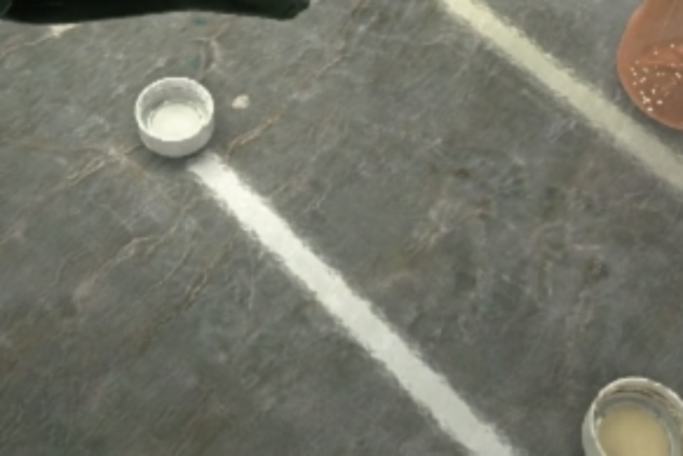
What distance is the white bottle cap seen at (174, 104) from the camera at? I need it in centimetres. Round it. ~46 centimeters
Can I get the width of the white bottle cap seen at (174, 104)? I need it in centimetres. Round it. ~3 centimeters
